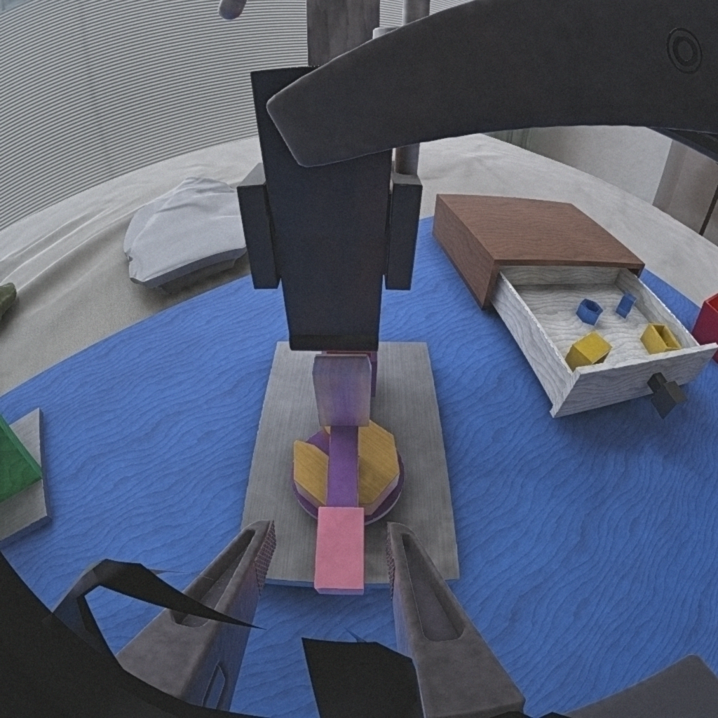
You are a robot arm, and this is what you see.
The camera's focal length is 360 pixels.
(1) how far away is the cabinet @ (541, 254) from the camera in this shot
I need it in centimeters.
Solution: 26.4
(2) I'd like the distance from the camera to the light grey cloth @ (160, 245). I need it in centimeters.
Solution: 36.7
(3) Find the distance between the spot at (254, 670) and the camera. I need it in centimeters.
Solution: 11.6
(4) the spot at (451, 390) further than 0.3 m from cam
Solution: No
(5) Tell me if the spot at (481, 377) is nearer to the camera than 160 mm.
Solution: No
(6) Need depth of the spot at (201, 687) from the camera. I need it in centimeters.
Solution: 4.1
